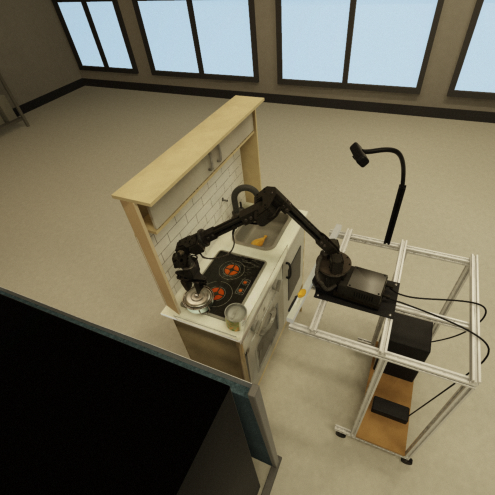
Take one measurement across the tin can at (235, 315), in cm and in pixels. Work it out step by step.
Actual span ≈ 8.4 cm
Edge pixels: (235, 302), (235, 331)
Apparent span = 331 - 302 = 29 px
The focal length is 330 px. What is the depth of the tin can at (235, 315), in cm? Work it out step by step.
Distance from the camera = focal length × actual span / apparent span = 330 × 8.4 / 29 = 95.6 cm
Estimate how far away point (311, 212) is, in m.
2.472
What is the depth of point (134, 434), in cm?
59.0
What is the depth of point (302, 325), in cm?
94.5
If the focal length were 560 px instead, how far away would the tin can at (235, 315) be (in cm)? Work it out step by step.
Distance from the camera = focal length × actual span / apparent span = 560 × 8.4 / 29 = 162.2 cm
